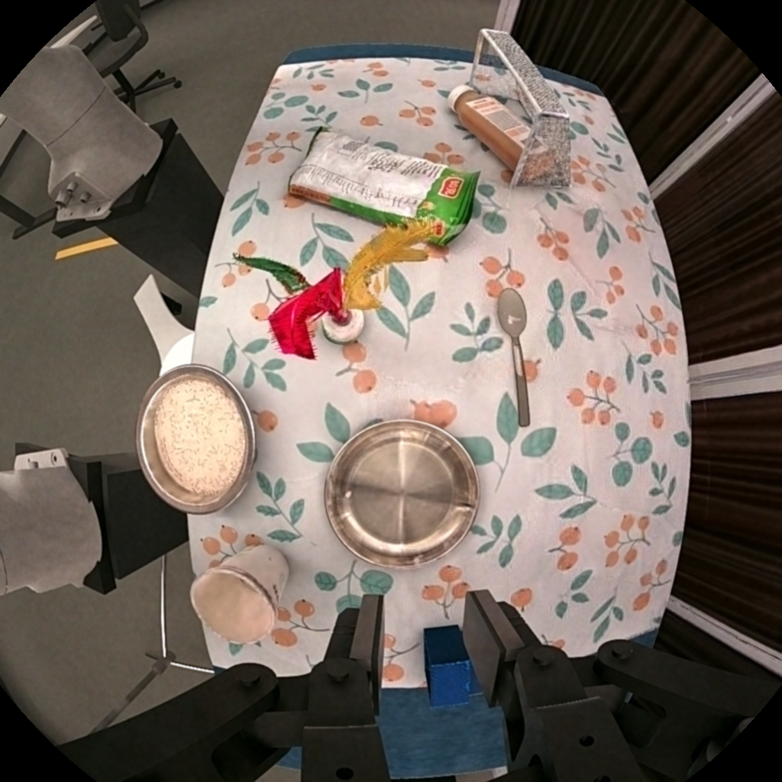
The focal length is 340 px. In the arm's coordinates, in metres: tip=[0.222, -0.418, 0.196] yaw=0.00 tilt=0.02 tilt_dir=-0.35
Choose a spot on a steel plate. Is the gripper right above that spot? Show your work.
Steel plate: at (415, 500)
Going straight down, the gripper lands at: (399, 494)
Error right in the image ≈ 0.015 m
Error up in the image ≈ -0.006 m
Image right, in the arm's axes = (cos(yaw), sin(yaw)) = (cos(0.00), sin(0.00)) = (1.000, 0.000)
Image up, in the arm's axes = (-sin(yaw), cos(yaw)) = (0.000, 1.000)
Move = error right * image right + error up * image up = 0.015 * (1.000, 0.000) + (-0.006) * (0.000, 1.000) = (0.015, -0.006) m
Goal = tip + move = (0.222, -0.418) + (0.015, -0.006) = (0.237, -0.424) m
Distance to move = sqrt(0.015^2 + (-0.006)^2) = 0.016 m
Lined up (within 0.02 m)? 0.016 < 0.02, so yes
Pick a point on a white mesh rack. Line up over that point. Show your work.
White mesh rack: at (532, 102)
Going straight down, the gripper lands at: (399, 494)
Error right in the image ≈ 0.122 m
Error up in the image ≈ 0.354 m
Image right, in the arm's axes = (cos(yaw), sin(yaw)) = (cos(0.00), sin(0.00)) = (1.000, 0.000)
Image up, in the arm's axes = (-sin(yaw), cos(yaw)) = (0.000, 1.000)
Move = error right * image right + error up * image up = 0.122 * (1.000, 0.000) + 0.354 * (0.000, 1.000) = (0.122, 0.354) m
Goal = tip + move = (0.222, -0.418) + (0.122, 0.354) = (0.344, -0.064) m
Distance to move = sqrt(0.122^2 + 0.354^2) = 0.374 m
Lined up before the move (within 0.02 m)? 0.374 >= 0.02, so no
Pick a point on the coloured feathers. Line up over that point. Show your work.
Coloured feathers: at (347, 311)
Going straight down, the gripper lands at: (399, 494)
Error right in the image ≈ -0.046 m
Error up in the image ≈ 0.158 m
Image right, in the arm's axes = (cos(yaw), sin(yaw)) = (cos(0.00), sin(0.00)) = (1.000, 0.000)
Image up, in the arm's axes = (-sin(yaw), cos(yaw)) = (0.000, 1.000)
Move = error right * image right + error up * image up = -0.046 * (1.000, 0.000) + 0.158 * (0.000, 1.000) = (-0.046, 0.158) m
Goal = tip + move = (0.222, -0.418) + (-0.046, 0.158) = (0.176, -0.260) m
Distance to move = sqrt((-0.046)^2 + 0.158^2) = 0.165 m
Lined up before the move (within 0.02 m)? 0.165 >= 0.02, so no
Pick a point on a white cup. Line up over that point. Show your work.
White cup: at (263, 560)
Going straight down, the gripper lands at: (399, 494)
Error right in the image ≈ -0.118 m
Error up in the image ≈ -0.057 m
Image right, in the arm's axes = (cos(yaw), sin(yaw)) = (cos(0.00), sin(0.00)) = (1.000, 0.000)
Image up, in the arm's axes = (-sin(yaw), cos(yaw)) = (0.000, 1.000)
Move = error right * image right + error up * image up = -0.118 * (1.000, 0.000) + (-0.057) * (0.000, 1.000) = (-0.118, -0.057) m
Goal = tip + move = (0.222, -0.418) + (-0.118, -0.057) = (0.104, -0.475) m
Distance to move = sqrt((-0.118)^2 + (-0.057)^2) = 0.131 m
Lined up before the move (within 0.02 m)? 0.131 >= 0.02, so no
